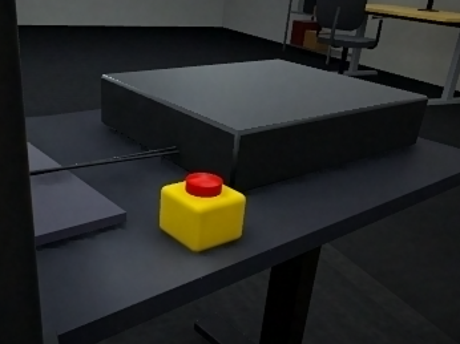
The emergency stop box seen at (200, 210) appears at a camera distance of 51cm.
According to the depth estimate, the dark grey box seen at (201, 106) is 73cm from the camera.
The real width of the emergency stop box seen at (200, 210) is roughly 9cm.
